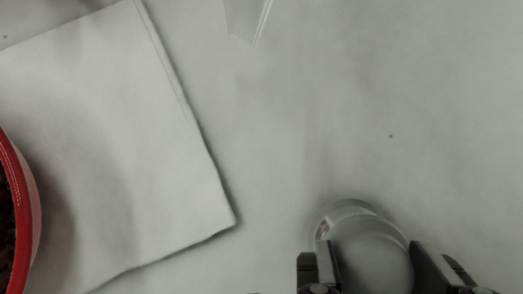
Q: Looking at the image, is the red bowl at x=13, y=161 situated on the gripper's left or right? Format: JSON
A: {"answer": "left"}
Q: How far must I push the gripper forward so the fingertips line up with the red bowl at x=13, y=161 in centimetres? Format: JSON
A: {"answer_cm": 1.8}
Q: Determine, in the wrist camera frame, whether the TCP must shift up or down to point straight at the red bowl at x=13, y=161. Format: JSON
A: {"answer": "up"}
